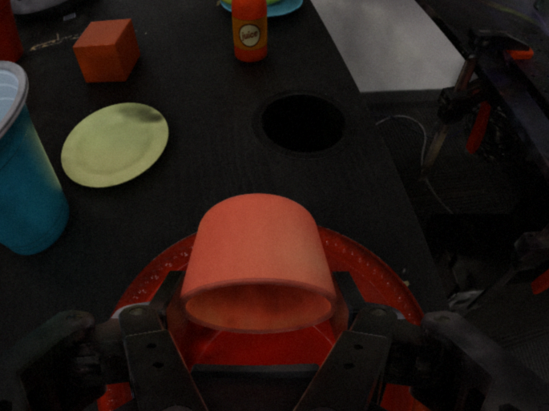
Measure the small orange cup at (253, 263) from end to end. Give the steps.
True size ≈ 4.9 cm
Edges: (188, 263), (327, 263)
Size in the image = 327 − 188 = 139 px
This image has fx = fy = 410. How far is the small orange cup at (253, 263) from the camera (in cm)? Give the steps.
Depth = focal length × true size ÷ size in the image = 410 × 4.9 ÷ 139 = 14.5 cm
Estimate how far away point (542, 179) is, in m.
0.447
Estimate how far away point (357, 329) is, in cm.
10.8
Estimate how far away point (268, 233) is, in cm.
13.7
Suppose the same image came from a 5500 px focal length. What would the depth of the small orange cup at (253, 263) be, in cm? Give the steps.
Depth = focal length × true size ÷ size in the image = 5500 × 4.9 ÷ 139 = 193.9 cm
